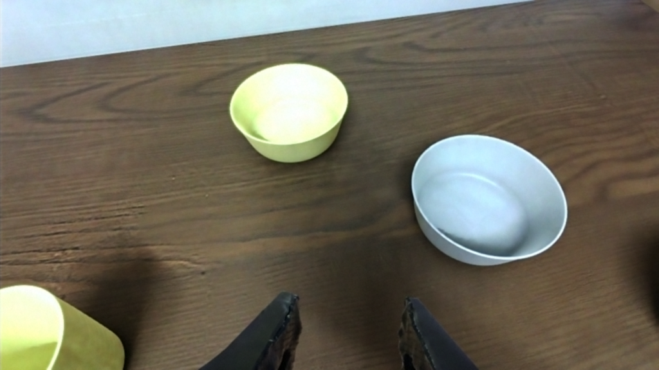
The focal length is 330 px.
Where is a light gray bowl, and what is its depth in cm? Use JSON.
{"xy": [482, 198], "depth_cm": 31.2}
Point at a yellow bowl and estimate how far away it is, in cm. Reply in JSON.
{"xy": [275, 123], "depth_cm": 37.7}
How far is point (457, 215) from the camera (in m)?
0.30
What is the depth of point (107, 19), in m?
0.44
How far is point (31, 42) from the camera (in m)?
0.44
